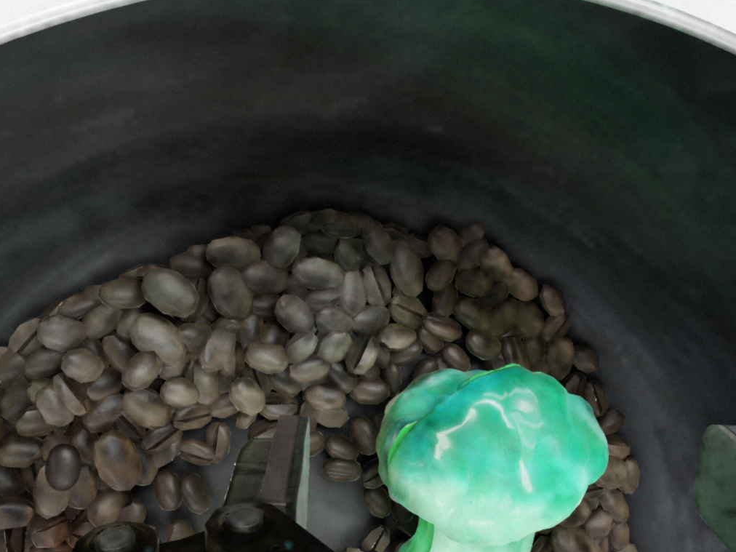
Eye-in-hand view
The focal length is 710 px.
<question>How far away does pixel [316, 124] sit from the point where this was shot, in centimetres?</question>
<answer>15.8 cm</answer>
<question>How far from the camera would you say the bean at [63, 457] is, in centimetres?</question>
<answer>15.9 cm</answer>
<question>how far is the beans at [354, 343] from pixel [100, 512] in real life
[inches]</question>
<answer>2.9 in</answer>
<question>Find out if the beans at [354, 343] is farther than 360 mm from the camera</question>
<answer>No</answer>
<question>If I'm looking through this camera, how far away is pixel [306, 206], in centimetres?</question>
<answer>18.2 cm</answer>
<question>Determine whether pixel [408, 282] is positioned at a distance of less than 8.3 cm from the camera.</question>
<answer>No</answer>
